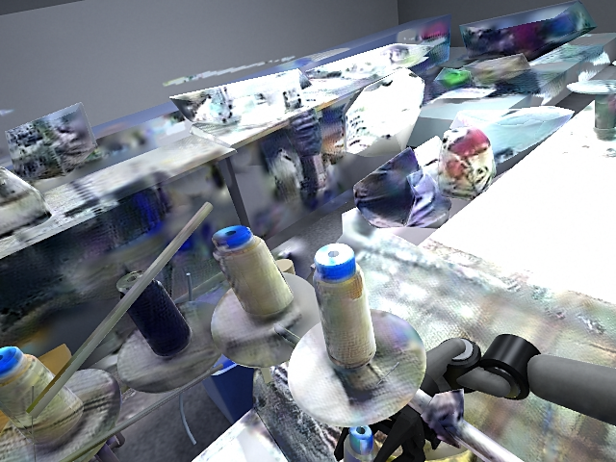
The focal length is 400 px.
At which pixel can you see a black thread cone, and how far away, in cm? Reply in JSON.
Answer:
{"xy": [147, 309], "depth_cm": 46.3}

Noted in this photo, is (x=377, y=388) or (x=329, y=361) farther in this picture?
(x=329, y=361)

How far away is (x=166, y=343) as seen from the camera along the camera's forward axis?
48.8 centimetres

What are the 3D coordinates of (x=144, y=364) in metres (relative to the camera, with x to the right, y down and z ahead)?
(-0.201, 0.165, 0.492)

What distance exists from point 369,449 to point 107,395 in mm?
310

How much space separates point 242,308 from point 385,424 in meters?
0.237

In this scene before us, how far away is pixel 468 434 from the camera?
1.108ft

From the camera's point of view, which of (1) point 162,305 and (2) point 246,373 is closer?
(1) point 162,305

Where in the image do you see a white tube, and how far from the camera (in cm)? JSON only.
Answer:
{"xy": [480, 444], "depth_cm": 33.0}

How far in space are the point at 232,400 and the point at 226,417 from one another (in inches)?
10.41

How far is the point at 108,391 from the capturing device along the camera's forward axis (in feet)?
1.553

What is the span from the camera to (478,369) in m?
0.507

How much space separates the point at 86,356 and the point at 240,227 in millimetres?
190

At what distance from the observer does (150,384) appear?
468 mm

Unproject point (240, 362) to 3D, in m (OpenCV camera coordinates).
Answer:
(-0.074, 0.143, 0.433)

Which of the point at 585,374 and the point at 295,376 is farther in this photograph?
the point at 585,374

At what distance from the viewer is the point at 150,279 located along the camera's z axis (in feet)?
1.357

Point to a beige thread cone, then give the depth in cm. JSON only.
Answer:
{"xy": [262, 294], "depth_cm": 45.0}

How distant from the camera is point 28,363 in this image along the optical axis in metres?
0.400

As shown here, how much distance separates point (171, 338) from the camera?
489 mm
